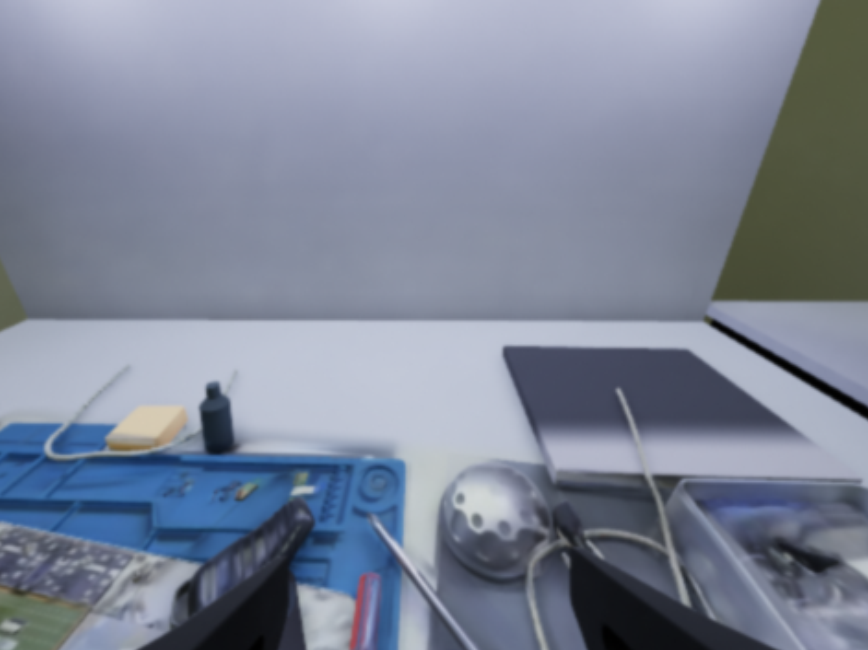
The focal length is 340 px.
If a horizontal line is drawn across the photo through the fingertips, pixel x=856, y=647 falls below it.
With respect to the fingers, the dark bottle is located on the left.
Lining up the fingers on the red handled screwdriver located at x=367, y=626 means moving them 3.0 cm left and 12.3 cm down.
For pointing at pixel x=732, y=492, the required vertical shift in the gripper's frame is down.
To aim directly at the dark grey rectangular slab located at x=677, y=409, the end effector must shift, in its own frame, down.
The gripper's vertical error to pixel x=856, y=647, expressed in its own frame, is 11.3 cm down.
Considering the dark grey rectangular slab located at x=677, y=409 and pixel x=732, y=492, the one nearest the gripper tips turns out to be pixel x=732, y=492.
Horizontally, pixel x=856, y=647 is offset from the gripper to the right.
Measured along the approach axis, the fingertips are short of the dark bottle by 24.0 cm.
